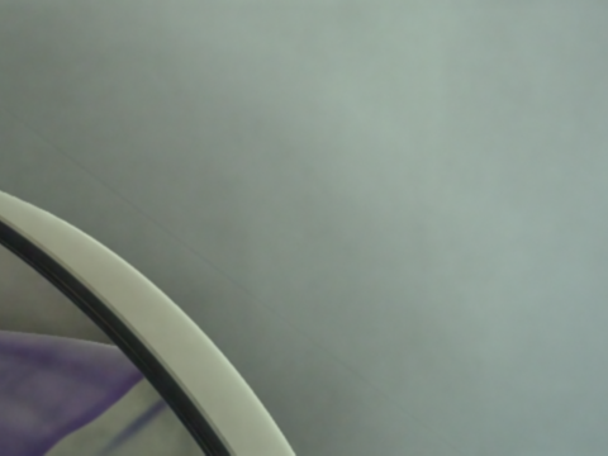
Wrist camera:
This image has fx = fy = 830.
Which has the lower depth value, the spot at (126, 318) or the spot at (370, 319)?
(A) the spot at (370, 319)
(B) the spot at (126, 318)
=> (B)
Which has the lower depth value, the spot at (156, 134) or the spot at (525, 88)?
(A) the spot at (156, 134)
(B) the spot at (525, 88)
=> (B)
Which has the lower depth value, the spot at (86, 124) or the spot at (338, 36)?
(A) the spot at (338, 36)
(B) the spot at (86, 124)
=> (A)
